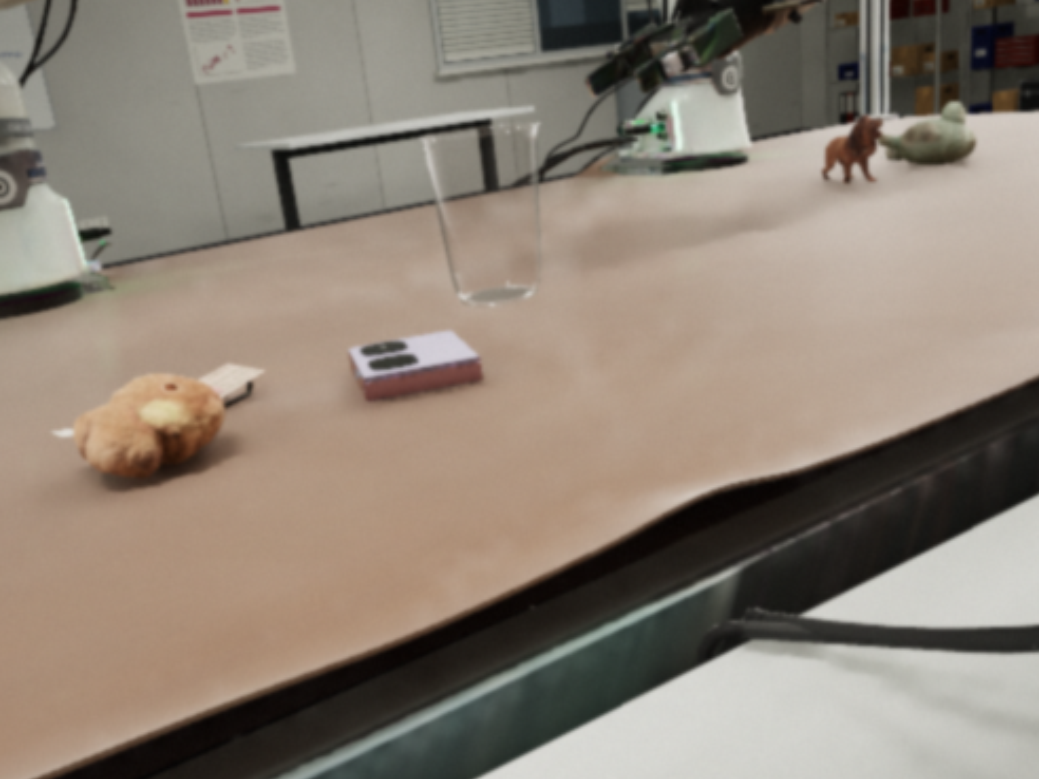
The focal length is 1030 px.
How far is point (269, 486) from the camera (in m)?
0.516
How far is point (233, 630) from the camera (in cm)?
37.7
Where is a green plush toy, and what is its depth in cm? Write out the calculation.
Location: (919, 144)
Edges: (893, 161), (964, 126)
Apparent span = √((964 − 893)² + (161 − 126)²) = 79 px
Real span ≈ 10.1 cm
Distance = focal length × real span / apparent span = 1030 × 10.1 / 79 = 131.7 cm
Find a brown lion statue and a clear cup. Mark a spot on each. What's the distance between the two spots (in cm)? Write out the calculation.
Brown lion statue: pixel (847, 144), depth ≈ 126.0 cm
Clear cup: pixel (488, 254), depth ≈ 82.4 cm
Offset across the image ≈ 48.6 cm
Depth offset = 126.0 − 82.4 = 43.6 cm
Distance = √(offset across the image² + depth offset²) = √(48.6² + 43.6²) = 65.3 cm
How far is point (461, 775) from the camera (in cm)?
32.6
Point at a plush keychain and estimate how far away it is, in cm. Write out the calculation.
Location: (178, 419)
Edges: (143, 375), (193, 453)
Apparent span = √((193 − 143)² + (453 − 375)²) = 93 px
Real span ≈ 5.0 cm
Distance = focal length × real span / apparent span = 1030 × 5.0 / 93 = 55.4 cm
